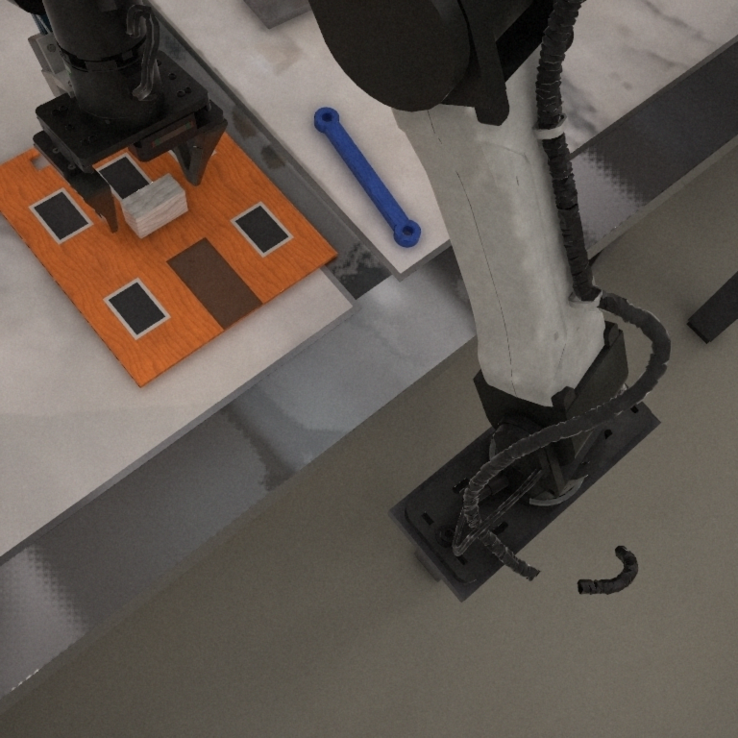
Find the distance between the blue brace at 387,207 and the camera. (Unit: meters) 0.677 metres.
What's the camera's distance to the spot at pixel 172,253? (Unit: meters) 0.645 metres.
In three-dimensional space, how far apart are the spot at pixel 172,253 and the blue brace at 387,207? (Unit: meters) 0.180 metres.
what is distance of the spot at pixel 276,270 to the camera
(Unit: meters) 0.648 metres.
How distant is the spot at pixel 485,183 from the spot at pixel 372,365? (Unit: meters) 0.294 metres.
